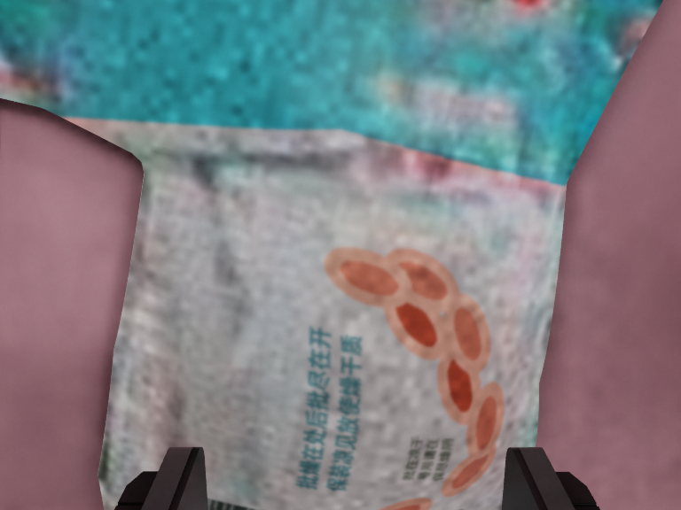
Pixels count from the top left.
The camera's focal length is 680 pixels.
- the point at column 34, row 370 offset from gripper (L/R): left: 98 mm
- the point at column 520, row 6/the point at column 403, row 161 closer to jaws: the point at column 403, row 161
- axial distance tip to the point at column 34, row 370: 62 mm
